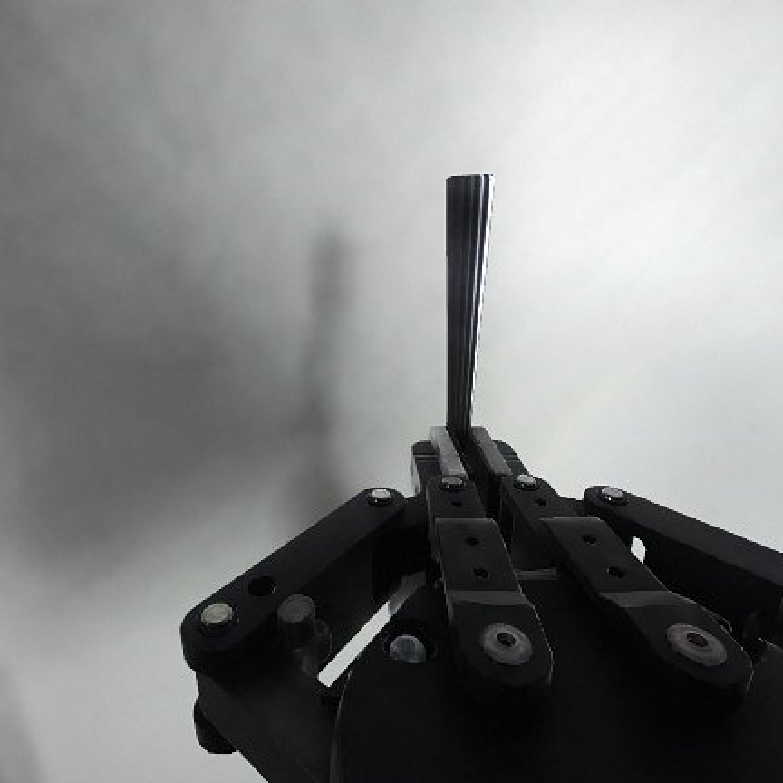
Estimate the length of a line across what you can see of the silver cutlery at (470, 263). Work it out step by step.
Physical span: about 7.8 cm
Edge pixels: (470, 174), (470, 427)
Span in pixels = 427 - 174 = 253 px
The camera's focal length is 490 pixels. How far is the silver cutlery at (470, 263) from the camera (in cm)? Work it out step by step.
Depth = focal length * physical span / span in pixels = 490 * 7.8 / 253 = 15.1 cm
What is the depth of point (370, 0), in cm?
20.7
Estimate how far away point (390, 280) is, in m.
0.243
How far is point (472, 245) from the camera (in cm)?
15.2
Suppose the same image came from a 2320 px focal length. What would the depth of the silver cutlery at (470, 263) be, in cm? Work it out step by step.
Depth = focal length * physical span / span in pixels = 2320 * 7.8 / 253 = 71.5 cm
